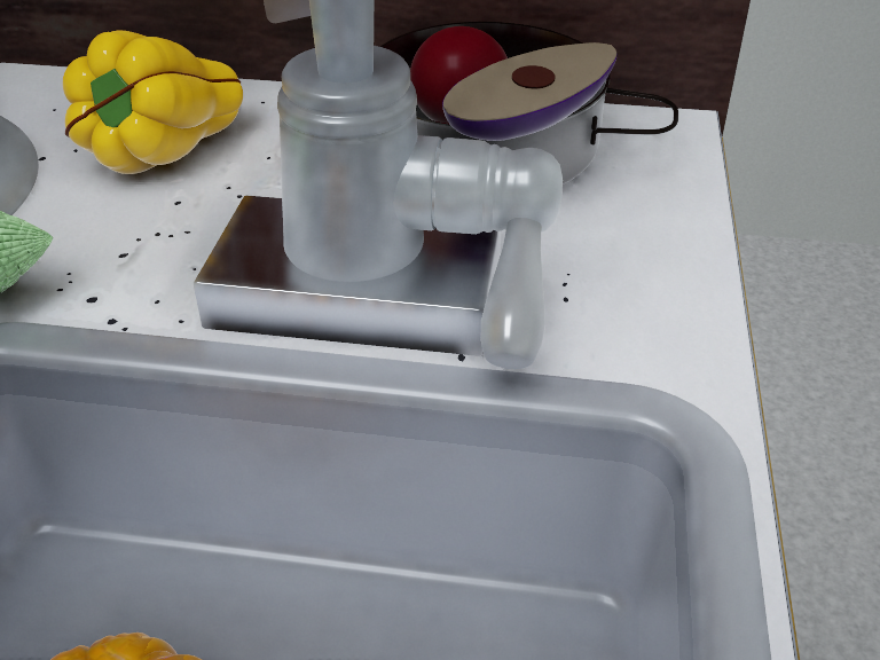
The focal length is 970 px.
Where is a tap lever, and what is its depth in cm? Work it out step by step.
Position in the image: (524, 335)
Opposite edges: (510, 368), (519, 217)
Apparent span = sqrt((519 - 510)^2 + (368 - 217)^2) = 151 px
Actual span ≈ 4.1 cm
Distance = focal length * actual span / apparent span = 970 * 4.1 / 151 = 26.3 cm
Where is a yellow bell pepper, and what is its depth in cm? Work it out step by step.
Position in the image: (124, 91)
Opposite edges: (65, 72), (209, 135)
Apparent span = sqrt((209 - 65)^2 + (135 - 72)^2) = 157 px
Actual span ≈ 5.3 cm
Distance = focal length * actual span / apparent span = 970 * 5.3 / 157 = 32.7 cm
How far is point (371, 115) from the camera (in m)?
0.244
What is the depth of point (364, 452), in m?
0.270
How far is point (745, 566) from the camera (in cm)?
21.3
